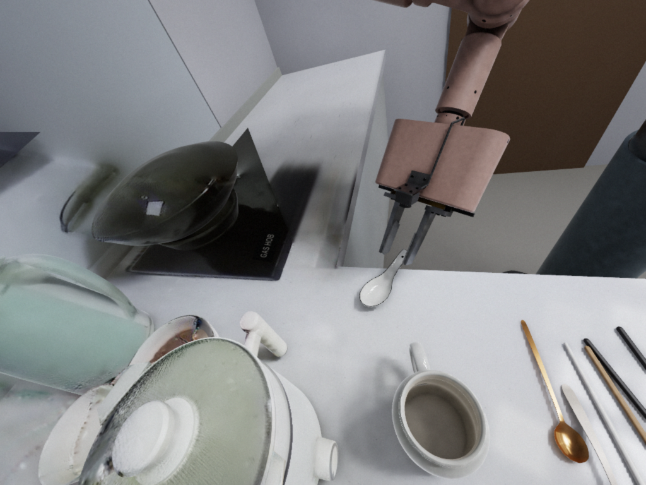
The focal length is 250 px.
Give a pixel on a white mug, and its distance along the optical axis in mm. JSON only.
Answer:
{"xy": [429, 420], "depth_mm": 289}

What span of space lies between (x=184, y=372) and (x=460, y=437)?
293mm

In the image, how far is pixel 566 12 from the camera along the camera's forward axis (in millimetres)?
1037

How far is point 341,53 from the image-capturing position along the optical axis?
133.0 cm

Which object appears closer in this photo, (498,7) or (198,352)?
(198,352)

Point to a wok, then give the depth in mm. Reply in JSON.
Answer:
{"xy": [180, 177], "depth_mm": 544}

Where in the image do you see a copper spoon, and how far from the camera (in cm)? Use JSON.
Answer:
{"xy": [563, 431], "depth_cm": 25.9}

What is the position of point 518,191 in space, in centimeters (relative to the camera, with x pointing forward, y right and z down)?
(150.2, 117.5, -30.5)

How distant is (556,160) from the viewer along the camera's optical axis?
4.897 feet

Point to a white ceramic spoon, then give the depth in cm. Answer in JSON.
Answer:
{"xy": [374, 292], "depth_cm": 41.6}

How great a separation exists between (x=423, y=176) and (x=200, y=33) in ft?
3.546

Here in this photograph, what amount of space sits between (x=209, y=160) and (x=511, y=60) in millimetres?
1474

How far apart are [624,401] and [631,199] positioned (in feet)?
1.491

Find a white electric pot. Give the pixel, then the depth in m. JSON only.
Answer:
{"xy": [319, 463], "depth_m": 0.258}

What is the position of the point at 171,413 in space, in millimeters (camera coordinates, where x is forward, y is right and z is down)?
(181, -109, 123)

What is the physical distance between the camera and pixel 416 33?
1.202 metres

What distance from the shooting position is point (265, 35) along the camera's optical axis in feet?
4.388

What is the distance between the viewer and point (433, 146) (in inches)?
13.02

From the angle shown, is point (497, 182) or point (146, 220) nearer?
point (146, 220)

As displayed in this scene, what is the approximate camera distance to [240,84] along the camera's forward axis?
1.145 m

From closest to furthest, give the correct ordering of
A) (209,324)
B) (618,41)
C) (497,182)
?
(209,324)
(618,41)
(497,182)

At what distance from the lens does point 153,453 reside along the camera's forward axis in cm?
16.2
